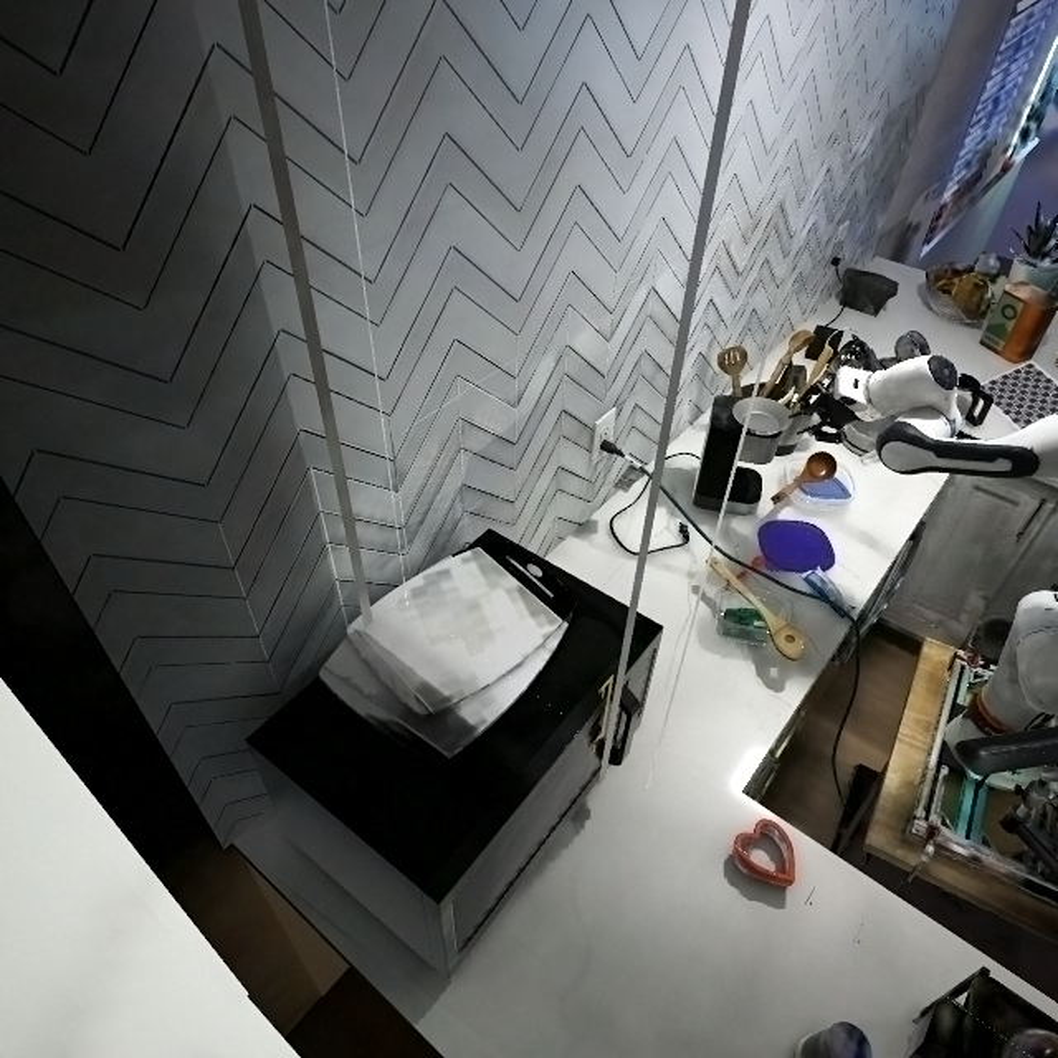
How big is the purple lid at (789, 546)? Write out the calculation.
Actual size ≈ 17.5 cm
Endpoints: (759, 546), (831, 546)
Size in pixels = 831 - 759 = 72 px
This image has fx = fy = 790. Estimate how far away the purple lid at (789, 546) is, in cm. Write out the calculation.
Depth = focal length * actual size / size in pixels = 790 * 17.5 / 72 = 192.0 cm
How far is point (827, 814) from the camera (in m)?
2.368
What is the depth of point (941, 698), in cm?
181.0
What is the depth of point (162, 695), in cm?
105.7
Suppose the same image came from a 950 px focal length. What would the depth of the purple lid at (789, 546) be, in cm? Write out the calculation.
Depth = focal length * actual size / size in pixels = 950 * 17.5 / 72 = 230.9 cm
